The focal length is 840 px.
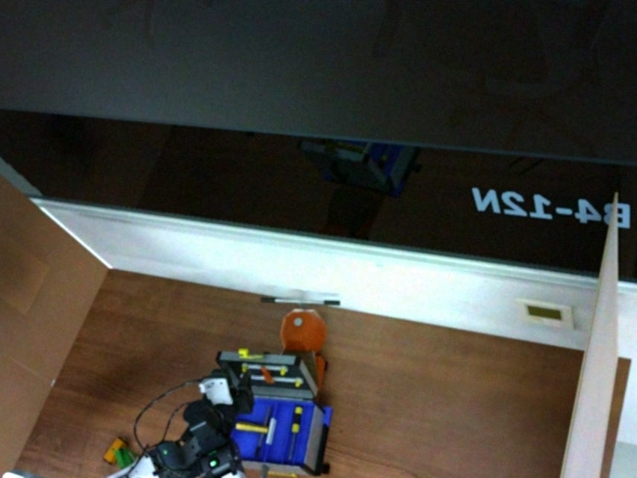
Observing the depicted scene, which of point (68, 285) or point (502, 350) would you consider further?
point (68, 285)

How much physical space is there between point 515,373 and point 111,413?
1.170 meters

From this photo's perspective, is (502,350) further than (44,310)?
No

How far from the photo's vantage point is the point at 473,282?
77.35 inches

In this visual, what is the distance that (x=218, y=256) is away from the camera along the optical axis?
91.99 inches

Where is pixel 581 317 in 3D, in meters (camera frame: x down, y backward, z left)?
(0.185, -1.950, -0.618)

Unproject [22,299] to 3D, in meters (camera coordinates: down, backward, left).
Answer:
(0.172, -2.413, 0.848)

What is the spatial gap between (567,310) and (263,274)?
2.805 feet

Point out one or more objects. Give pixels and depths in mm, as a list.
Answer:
- toolbox (313, 454): 2097 mm

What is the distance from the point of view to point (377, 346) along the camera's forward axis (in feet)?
7.559

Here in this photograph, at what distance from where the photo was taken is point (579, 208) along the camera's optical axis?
1.563 m

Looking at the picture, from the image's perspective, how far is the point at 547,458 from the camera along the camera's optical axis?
201.8 centimetres

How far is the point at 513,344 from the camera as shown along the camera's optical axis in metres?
2.187

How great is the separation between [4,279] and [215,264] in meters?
0.580

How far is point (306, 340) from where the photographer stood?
2.260 m

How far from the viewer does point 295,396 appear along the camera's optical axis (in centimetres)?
213.8

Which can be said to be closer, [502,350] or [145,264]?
[502,350]

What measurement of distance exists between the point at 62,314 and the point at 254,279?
2.051ft
